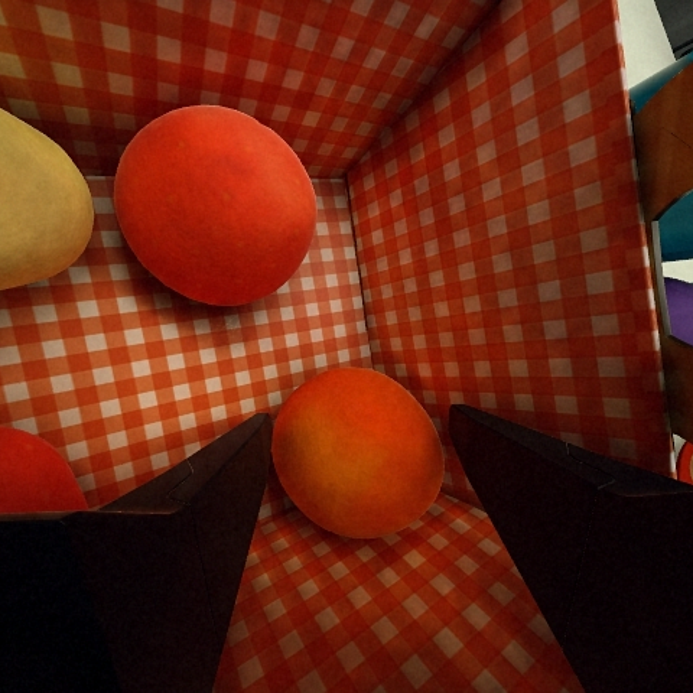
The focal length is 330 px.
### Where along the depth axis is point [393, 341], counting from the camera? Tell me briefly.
It's 13.1 centimeters away.

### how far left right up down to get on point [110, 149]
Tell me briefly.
7.4 centimeters left and 8.2 centimeters up should do it.

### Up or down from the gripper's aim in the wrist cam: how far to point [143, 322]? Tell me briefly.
Nudge it 3.2 centimeters up.

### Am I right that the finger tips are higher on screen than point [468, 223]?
No.

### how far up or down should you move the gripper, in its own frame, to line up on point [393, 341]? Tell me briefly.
Just 1.9 centimeters up.

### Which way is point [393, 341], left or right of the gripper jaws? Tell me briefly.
Confirmed: right.

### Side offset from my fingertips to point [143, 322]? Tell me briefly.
Estimate: 7.0 centimeters left.

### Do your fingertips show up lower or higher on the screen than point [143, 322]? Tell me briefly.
The fingertips are lower in the picture.

